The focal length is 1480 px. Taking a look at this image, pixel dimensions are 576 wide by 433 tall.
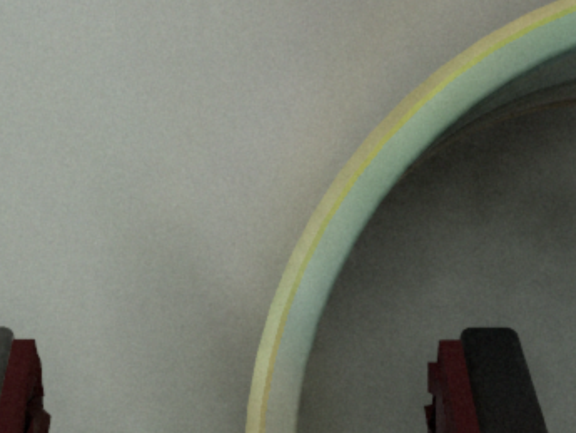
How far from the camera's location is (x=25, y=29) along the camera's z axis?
189mm

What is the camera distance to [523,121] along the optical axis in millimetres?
190

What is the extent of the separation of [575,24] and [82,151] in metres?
0.075

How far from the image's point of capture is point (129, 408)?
0.186 meters

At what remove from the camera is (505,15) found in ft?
0.627

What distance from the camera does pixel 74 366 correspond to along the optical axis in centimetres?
18.6

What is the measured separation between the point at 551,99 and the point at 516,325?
0.096 feet

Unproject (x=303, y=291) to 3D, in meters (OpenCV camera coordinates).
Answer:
(0.001, 0.007, 0.133)

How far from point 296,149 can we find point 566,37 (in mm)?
59

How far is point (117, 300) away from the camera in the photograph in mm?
187

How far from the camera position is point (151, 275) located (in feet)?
0.614

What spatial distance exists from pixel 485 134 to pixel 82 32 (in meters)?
0.053

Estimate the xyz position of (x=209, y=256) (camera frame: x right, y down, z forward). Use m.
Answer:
(-0.010, 0.005, 0.188)

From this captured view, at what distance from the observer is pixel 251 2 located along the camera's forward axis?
0.625 feet

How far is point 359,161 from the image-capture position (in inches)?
5.30

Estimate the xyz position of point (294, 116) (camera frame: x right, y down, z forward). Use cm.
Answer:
(0.1, -1.3, 18.9)
